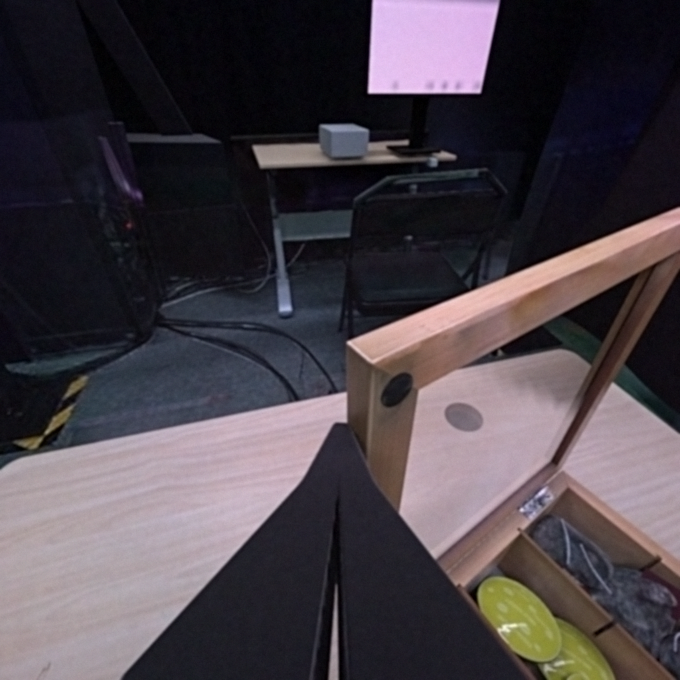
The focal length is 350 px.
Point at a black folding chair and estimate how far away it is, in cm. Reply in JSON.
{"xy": [392, 279], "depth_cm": 123.9}
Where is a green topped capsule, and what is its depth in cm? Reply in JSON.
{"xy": [518, 610], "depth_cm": 23.7}
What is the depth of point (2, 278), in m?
1.249
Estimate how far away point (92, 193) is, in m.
1.227
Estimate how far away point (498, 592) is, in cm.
24.9
